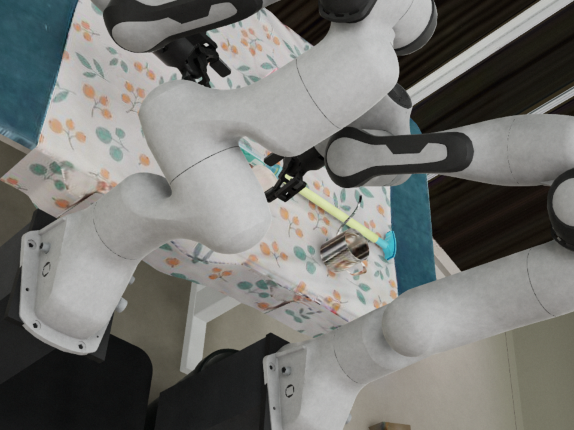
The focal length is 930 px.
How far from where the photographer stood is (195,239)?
1272mm

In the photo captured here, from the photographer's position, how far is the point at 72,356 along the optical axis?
2.08 meters

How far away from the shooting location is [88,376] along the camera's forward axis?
2.08 meters

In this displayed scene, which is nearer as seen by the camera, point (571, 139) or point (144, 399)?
point (571, 139)

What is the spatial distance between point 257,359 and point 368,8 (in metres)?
0.82

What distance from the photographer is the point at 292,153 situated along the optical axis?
121.6 cm

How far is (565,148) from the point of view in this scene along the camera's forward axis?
1.35 m

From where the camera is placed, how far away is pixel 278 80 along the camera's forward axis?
3.898 ft

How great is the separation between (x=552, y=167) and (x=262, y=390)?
644 mm

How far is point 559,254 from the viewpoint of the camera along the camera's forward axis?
1355mm

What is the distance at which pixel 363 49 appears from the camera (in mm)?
1146

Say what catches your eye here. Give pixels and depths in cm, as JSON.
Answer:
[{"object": "silver metal mug", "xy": [338, 257], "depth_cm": 192.4}]

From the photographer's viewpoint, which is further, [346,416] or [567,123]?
[346,416]

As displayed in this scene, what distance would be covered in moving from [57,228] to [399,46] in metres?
0.58

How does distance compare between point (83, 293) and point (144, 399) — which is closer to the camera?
point (83, 293)

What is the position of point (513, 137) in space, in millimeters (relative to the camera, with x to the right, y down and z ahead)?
(337, -116, 1396)

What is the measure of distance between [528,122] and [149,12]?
58.2 cm

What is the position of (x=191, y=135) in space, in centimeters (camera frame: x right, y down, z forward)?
(-12.7, -10.5, 122.5)
